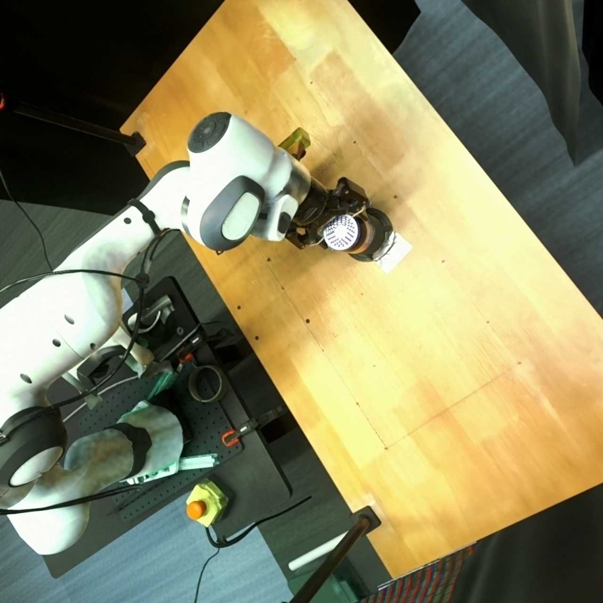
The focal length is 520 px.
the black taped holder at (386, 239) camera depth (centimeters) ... 100.2
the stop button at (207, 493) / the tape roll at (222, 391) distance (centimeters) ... 23.1
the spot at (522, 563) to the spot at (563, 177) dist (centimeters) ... 113.9
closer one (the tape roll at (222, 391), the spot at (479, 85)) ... tape roll at (222, 391)
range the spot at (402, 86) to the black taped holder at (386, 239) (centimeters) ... 28.4
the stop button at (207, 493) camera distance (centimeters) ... 118.5
